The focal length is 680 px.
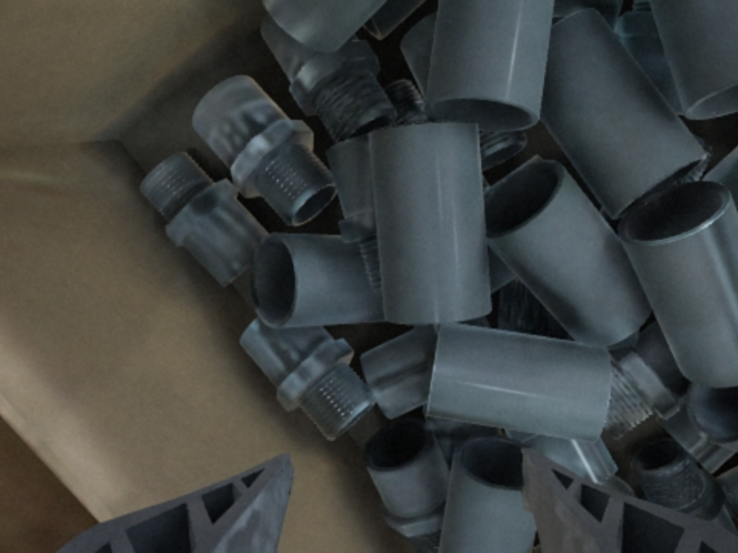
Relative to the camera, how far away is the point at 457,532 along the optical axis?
0.20 metres

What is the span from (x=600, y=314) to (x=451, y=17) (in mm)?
86

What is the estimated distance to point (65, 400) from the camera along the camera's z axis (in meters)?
0.15

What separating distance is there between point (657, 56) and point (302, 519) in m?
0.17

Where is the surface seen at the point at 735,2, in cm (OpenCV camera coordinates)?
(7.8, -5.8, 14.1)

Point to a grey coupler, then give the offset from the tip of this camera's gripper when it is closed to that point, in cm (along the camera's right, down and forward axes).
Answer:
[537, 374], offset (3.9, -1.2, 6.4)

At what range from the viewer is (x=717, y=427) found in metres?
0.19

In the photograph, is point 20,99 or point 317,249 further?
point 317,249

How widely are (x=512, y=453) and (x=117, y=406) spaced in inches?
4.58

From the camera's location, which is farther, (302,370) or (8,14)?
(302,370)

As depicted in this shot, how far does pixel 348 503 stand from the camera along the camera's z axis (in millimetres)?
227

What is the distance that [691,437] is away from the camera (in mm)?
210

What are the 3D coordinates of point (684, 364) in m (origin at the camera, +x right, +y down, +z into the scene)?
(0.086, 0.024, 0.181)

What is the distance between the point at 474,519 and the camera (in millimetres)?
192

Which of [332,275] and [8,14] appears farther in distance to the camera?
[332,275]

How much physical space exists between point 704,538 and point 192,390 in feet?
0.49

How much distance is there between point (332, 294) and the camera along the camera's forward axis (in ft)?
0.65

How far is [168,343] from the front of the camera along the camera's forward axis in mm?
199
